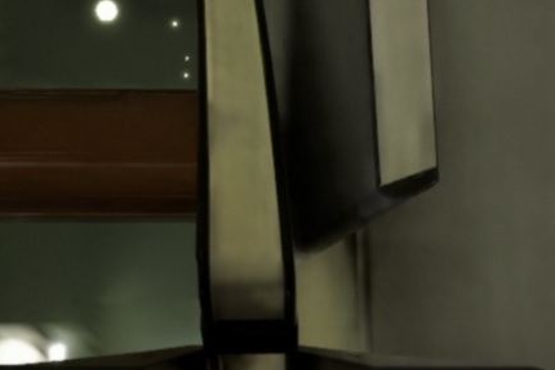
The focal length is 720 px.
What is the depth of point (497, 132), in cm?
20.2
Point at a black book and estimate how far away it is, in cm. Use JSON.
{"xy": [235, 43], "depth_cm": 16.8}
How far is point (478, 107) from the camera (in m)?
0.203
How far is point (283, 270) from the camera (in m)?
0.118
